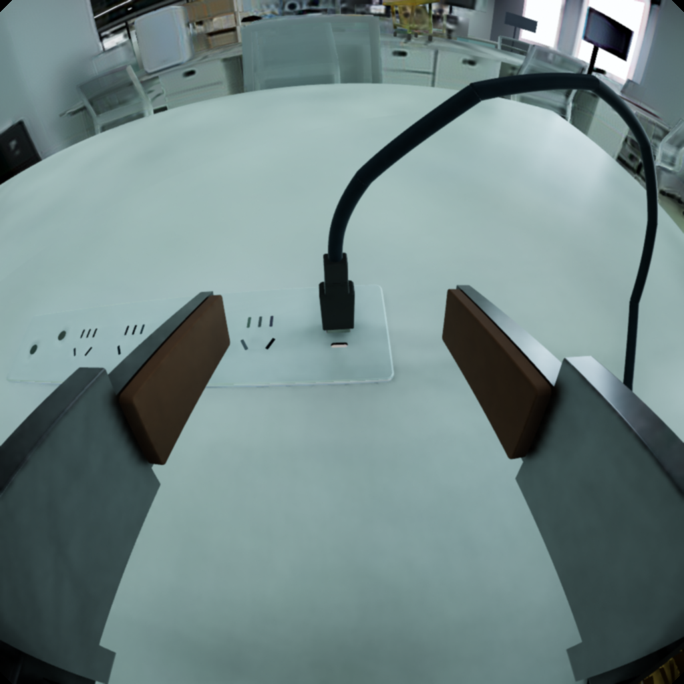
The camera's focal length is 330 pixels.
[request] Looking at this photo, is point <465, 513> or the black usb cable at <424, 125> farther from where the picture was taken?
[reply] point <465, 513>
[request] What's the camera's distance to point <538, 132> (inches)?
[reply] 14.7 inches
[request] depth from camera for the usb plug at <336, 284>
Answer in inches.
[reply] 5.3 inches
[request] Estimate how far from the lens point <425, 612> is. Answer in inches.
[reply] 3.8 inches
